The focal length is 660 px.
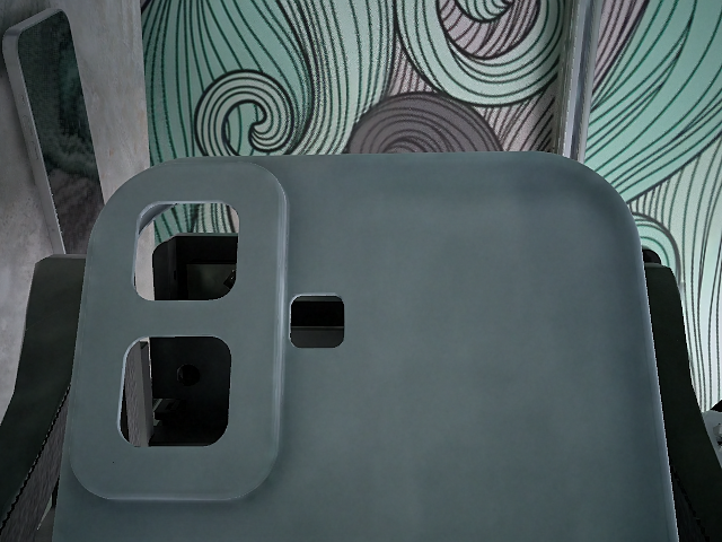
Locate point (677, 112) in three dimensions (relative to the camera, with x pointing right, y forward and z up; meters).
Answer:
(0.321, 0.666, 0.161)

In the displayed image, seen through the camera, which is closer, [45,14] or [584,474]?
[584,474]

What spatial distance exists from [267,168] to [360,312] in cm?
2.4

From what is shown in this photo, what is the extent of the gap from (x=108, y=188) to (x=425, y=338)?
0.456m

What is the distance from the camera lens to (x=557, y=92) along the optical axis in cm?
66.0

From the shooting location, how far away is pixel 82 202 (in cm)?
42.0

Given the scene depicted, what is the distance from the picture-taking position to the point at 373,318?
0.275 ft

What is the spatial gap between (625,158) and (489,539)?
0.671 metres

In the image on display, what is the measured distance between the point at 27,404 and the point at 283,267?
5.1cm

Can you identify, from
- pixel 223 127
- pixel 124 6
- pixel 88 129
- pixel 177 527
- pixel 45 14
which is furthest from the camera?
pixel 223 127

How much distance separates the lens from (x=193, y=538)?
0.077 m

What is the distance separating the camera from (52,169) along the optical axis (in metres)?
0.376

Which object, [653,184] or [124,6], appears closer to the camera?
[124,6]

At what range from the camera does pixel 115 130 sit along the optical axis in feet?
1.643

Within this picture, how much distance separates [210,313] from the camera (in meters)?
0.082

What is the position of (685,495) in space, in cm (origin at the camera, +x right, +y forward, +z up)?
(4.5, 9.2, -3.1)

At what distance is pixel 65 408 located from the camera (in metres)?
0.105
